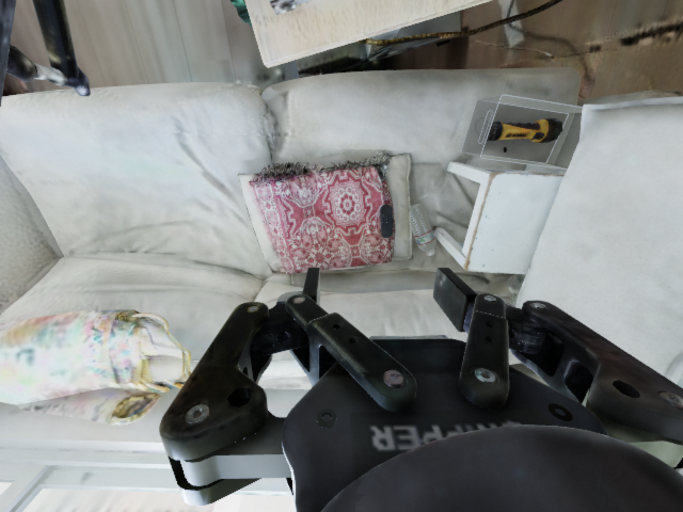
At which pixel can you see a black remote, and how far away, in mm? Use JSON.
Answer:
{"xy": [384, 221], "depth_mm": 840}

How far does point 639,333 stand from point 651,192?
0.254m

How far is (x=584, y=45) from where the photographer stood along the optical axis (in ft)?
3.467

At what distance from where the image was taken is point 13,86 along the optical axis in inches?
45.08

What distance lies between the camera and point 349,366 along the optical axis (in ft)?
0.253

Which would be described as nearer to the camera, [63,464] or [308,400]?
[308,400]

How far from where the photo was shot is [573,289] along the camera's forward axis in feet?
1.830

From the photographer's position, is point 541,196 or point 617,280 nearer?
point 617,280

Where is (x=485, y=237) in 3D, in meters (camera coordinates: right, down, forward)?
(0.376, -0.049, 0.685)

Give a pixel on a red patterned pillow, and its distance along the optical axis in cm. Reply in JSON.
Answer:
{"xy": [350, 205], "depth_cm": 82.2}

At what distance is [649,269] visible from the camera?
0.447 m

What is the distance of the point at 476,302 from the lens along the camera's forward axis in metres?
0.116

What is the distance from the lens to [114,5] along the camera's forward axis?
40.51 inches

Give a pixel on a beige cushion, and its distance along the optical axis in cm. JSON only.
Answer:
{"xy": [395, 174], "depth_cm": 83.0}

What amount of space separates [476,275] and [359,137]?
0.721 metres

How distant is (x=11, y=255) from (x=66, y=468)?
0.737 m

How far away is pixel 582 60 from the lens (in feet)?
3.532

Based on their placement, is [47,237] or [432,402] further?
[47,237]

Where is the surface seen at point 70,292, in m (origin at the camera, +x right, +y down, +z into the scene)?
(-0.947, 0.129, 0.915)

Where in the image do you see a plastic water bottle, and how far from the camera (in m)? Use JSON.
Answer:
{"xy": [419, 228], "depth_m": 0.917}

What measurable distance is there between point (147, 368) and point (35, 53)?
142.9 centimetres

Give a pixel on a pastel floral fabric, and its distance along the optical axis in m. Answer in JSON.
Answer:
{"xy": [121, 350], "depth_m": 0.715}
